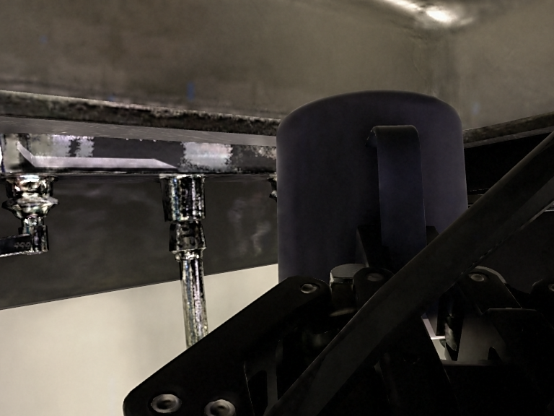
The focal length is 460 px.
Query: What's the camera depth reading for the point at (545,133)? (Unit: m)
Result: Estimated at 0.423 m.
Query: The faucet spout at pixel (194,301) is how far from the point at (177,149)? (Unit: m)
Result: My estimate is 0.108 m.
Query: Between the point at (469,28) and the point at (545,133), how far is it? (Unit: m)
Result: ~0.127 m
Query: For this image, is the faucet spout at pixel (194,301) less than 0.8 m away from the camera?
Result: Yes
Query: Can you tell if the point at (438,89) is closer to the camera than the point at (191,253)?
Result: No
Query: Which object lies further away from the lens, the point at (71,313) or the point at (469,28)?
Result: The point at (469,28) is the farther one.
